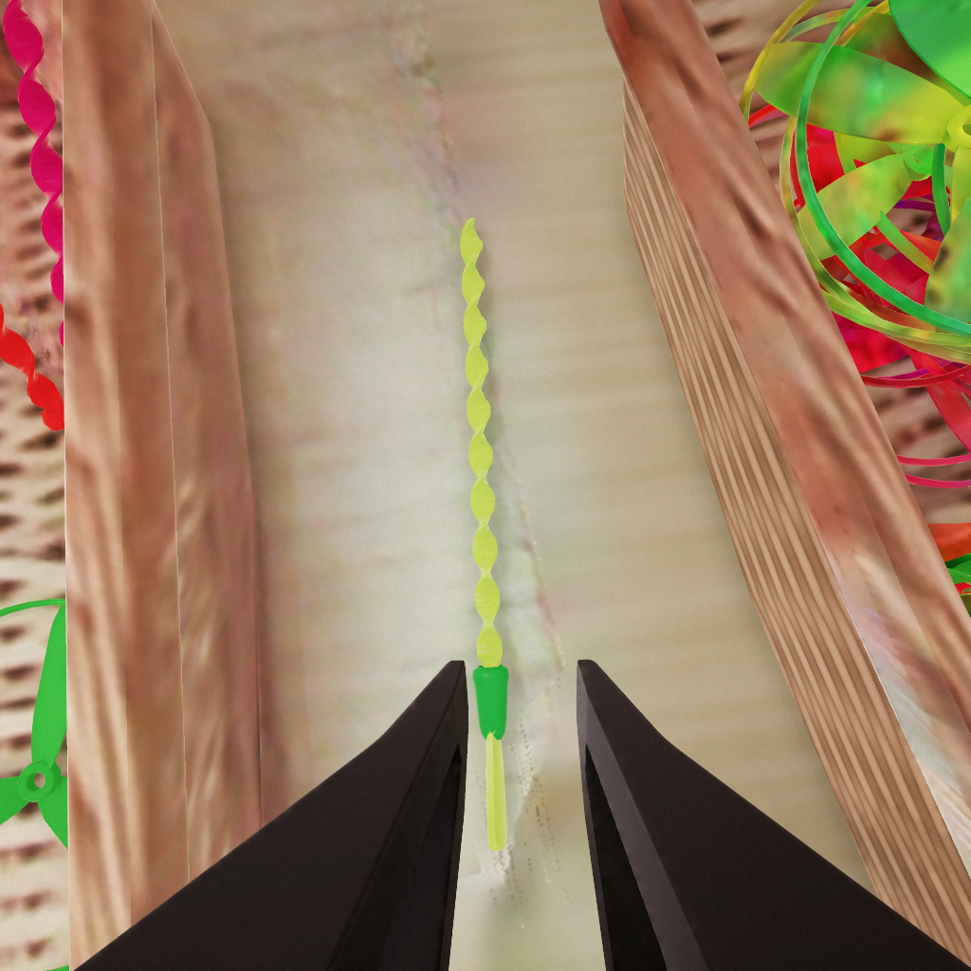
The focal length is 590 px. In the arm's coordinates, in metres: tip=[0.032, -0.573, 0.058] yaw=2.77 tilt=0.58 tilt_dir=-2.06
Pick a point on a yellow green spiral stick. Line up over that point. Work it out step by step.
Yellow green spiral stick: at (483, 678)
Where the gripper would land: (499, 641)
Gap right in the image ≈ -0.006 m
Gap up in the image ≈ -0.012 m
Image right, in the arm's axes = (cos(yaw), sin(yaw)) = (cos(2.77), sin(2.77)) = (-0.932, 0.363)
Image up, in the arm's axes = (-sin(yaw), cos(yaw)) = (-0.363, -0.932)
Move = gap right · image right + gap up · image up = -0.006 · (-0.932, 0.363) + (-0.012) · (-0.363, -0.932) = (0.010, 0.009) m
Target = tip + move = (0.032, -0.573) + (0.010, 0.009) = (0.042, -0.564) m
Distance to move = √(0.010² + 0.009²) = 0.013 m
Lined up already (within 0.02 m)? 0.013 < 0.02, so yes
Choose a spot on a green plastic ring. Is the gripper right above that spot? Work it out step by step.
Green plastic ring: at (943, 314)
Where the gripper would land: (499, 641)
Gap right in the image ≈ 0.117 m
Gap up in the image ≈ 0.088 m
Image right, in the arm's axes = (cos(yaw), sin(yaw)) = (cos(2.77), sin(2.77)) = (-0.932, 0.363)
Image up, in the arm's axes = (-sin(yaw), cos(yaw)) = (-0.363, -0.932)
Move = gap right · image right + gap up · image up = 0.117 · (-0.932, 0.363) + 0.088 · (-0.363, -0.932) = (-0.141, -0.040) m
Target = tip + move = (0.032, -0.573) + (-0.141, -0.040) = (-0.109, -0.613) m
Distance to move = √((-0.141)² + (-0.040)²) = 0.147 m
Lined up (within 0.02 m)? 0.147 ≥ 0.02, so no
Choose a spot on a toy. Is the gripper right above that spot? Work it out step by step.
Toy: at (35, 97)
Where the gripper would land: (499, 641)
Gap right in the image ≈ -0.146 m
Gap up in the image ≈ 0.174 m
Image right, in the arm's axes = (cos(yaw), sin(yaw)) = (cos(2.77), sin(2.77)) = (-0.932, 0.363)
Image up, in the arm's axes = (-sin(yaw), cos(yaw)) = (-0.363, -0.932)
Move = gap right · image right + gap up · image up = -0.146 · (-0.932, 0.363) + 0.174 · (-0.363, -0.932) = (0.073, -0.215) m
Target = tip + move = (0.032, -0.573) + (0.073, -0.215) = (0.105, -0.788) m
Distance to move = √(0.073² + (-0.215)²) = 0.227 m
Lined up (within 0.02 m)? 0.227 ≥ 0.02, so no
